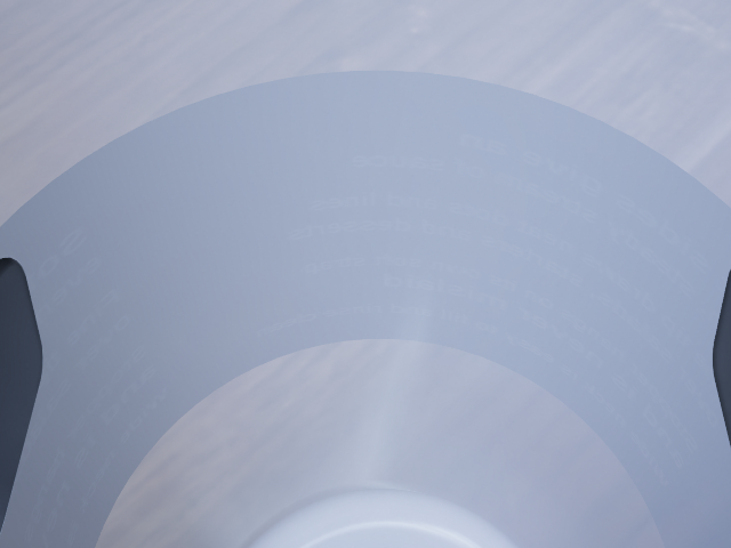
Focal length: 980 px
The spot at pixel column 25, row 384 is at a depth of 2.9 inches.
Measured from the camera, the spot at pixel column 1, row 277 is 2.7 inches away.
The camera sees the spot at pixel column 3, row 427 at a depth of 2.7 inches.
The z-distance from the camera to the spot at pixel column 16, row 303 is 2.8 inches.
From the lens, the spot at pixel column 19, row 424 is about 2.8 inches away.
